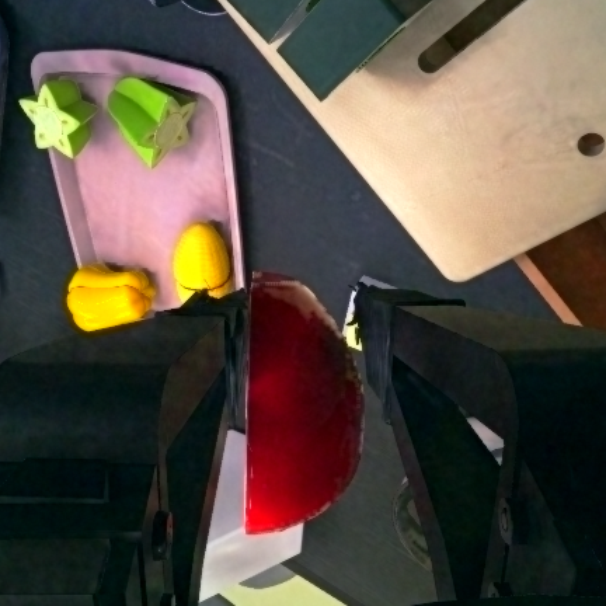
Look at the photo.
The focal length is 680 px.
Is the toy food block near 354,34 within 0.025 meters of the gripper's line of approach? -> Nope.
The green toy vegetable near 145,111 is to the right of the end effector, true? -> Nope.
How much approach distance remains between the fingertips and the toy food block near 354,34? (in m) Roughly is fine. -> The toy food block near 354,34 lies ahead of the gripper tips, along the gripper axis, by 0.07 meters.
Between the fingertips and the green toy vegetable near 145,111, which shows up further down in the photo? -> In the photo, the fingertips appear further down.
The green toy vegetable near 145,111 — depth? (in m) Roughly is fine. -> From the viewpoint of this photo, the green toy vegetable near 145,111 is 0.40 meters away.
